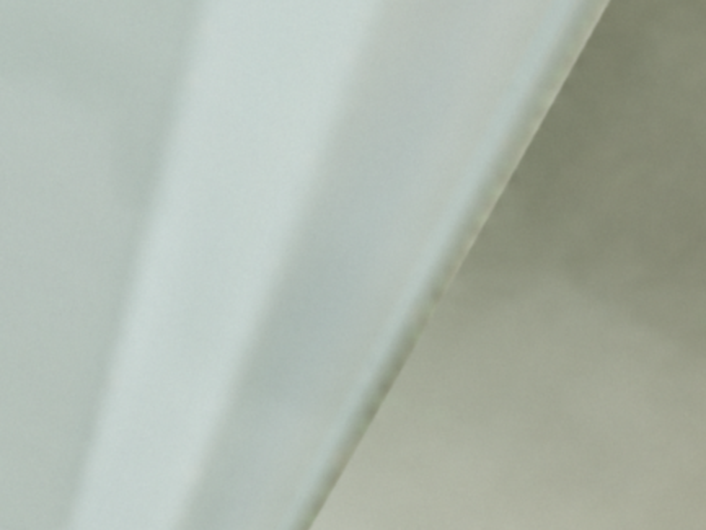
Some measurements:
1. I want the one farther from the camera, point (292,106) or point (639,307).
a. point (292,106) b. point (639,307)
b
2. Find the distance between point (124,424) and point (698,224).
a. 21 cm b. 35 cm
a
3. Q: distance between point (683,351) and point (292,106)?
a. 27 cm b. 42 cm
a
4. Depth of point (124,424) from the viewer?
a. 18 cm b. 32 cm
a
